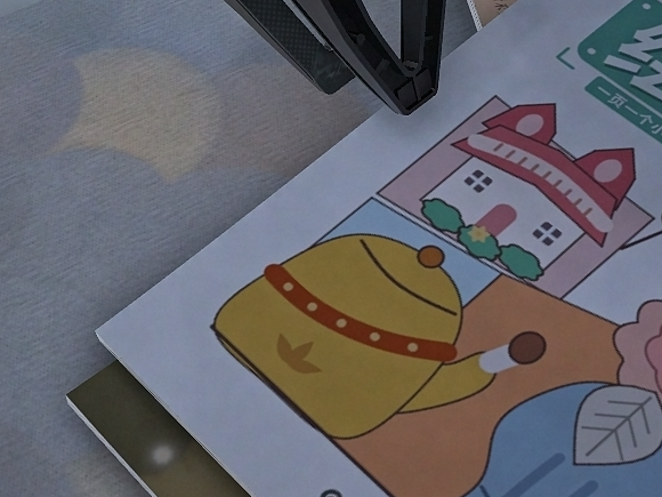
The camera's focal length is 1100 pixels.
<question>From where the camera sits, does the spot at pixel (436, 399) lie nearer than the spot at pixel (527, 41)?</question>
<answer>yep</answer>
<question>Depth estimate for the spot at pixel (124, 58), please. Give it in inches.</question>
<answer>15.0</answer>
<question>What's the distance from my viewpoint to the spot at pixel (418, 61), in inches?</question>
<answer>11.6</answer>
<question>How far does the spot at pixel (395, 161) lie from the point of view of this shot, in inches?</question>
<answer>12.3</answer>
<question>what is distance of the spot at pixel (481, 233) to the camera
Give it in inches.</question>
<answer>11.6</answer>
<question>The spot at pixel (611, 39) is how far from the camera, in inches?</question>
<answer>13.0</answer>
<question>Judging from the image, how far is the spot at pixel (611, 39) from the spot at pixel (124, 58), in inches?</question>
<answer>6.3</answer>
